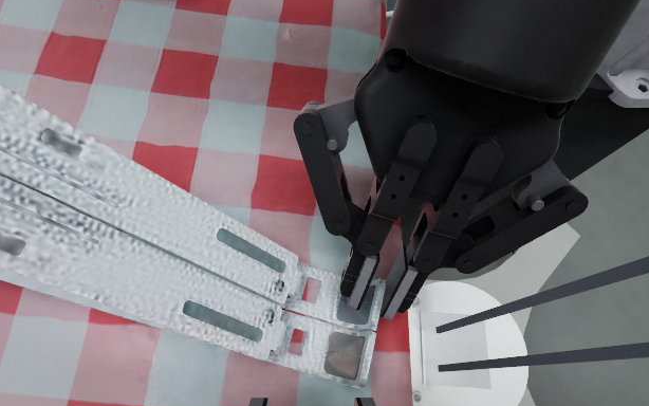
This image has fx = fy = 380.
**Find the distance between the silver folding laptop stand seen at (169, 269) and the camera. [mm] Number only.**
167

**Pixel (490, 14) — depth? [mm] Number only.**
121

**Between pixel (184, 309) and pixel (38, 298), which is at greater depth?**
pixel (38, 298)

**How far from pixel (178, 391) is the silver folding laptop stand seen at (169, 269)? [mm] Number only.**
75

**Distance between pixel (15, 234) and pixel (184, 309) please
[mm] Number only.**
70

